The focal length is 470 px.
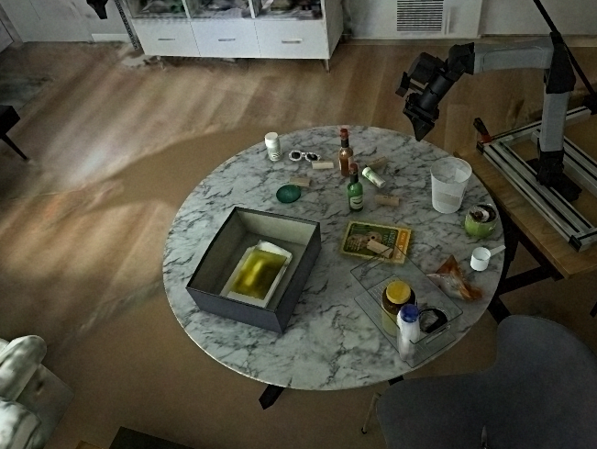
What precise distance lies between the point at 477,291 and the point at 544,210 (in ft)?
1.26

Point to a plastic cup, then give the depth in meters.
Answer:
(450, 173), 1.423 meters

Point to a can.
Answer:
(471,226)

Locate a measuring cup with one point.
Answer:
(480, 261)

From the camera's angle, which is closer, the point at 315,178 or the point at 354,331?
the point at 354,331

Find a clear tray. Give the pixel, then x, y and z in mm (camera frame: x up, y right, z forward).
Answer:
(417,353), at (-294, 273, 1071)

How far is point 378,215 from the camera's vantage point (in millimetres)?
1462

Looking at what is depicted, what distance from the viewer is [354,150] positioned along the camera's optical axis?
1.69 meters

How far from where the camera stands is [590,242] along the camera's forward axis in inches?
50.70

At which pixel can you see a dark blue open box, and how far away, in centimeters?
(294, 240), 142.0 centimeters

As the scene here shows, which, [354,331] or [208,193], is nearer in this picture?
[354,331]

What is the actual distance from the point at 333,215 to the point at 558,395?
0.77 m

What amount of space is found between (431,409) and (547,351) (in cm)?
36.2

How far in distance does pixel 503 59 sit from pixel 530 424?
3.090 ft

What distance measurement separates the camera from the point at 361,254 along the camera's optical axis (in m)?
1.35

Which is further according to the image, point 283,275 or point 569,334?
point 283,275

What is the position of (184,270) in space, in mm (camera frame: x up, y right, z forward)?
(-140, -347, 1423)

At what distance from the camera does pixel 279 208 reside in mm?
1543

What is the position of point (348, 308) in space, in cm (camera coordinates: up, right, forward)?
(-22.6, 13.2, 125.3)

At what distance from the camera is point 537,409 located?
1204mm

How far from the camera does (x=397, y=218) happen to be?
144.4cm

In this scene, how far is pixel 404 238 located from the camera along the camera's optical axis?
1.37 meters
